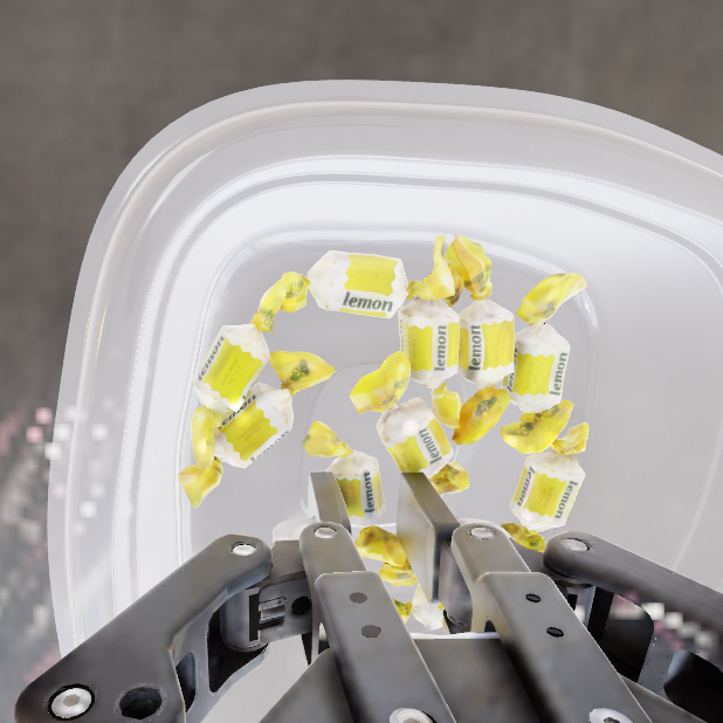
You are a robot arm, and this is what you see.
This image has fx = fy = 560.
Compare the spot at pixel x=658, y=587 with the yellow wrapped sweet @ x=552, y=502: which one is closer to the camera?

The spot at pixel x=658, y=587

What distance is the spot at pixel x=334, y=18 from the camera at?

~15.2 cm

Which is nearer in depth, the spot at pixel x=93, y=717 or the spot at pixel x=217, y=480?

The spot at pixel x=93, y=717

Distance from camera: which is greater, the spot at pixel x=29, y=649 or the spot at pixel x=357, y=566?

The spot at pixel x=29, y=649

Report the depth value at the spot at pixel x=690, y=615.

~10.3 cm

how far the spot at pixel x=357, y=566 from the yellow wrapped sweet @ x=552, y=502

~9.7 cm

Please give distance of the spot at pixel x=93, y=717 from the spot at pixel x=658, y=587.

~10.1 cm

